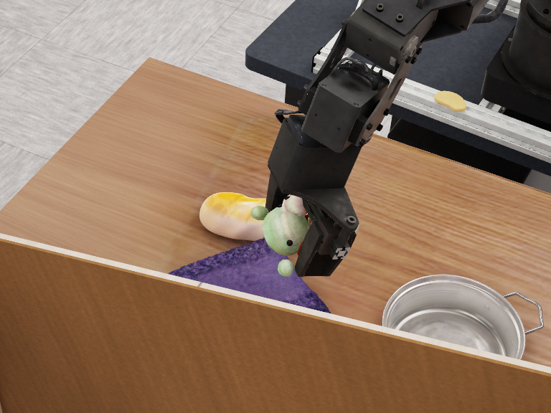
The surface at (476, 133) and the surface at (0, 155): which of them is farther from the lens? the surface at (0, 155)
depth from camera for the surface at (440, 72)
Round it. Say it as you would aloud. forty-two inches
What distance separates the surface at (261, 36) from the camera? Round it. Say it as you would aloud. forty-three inches
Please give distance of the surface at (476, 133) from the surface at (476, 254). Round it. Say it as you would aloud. eight inches
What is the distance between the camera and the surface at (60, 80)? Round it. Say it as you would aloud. eighty-two inches
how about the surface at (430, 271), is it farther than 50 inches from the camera no
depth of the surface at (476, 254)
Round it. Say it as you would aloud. thirty-three inches
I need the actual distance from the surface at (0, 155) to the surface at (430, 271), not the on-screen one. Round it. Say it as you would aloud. fifty inches
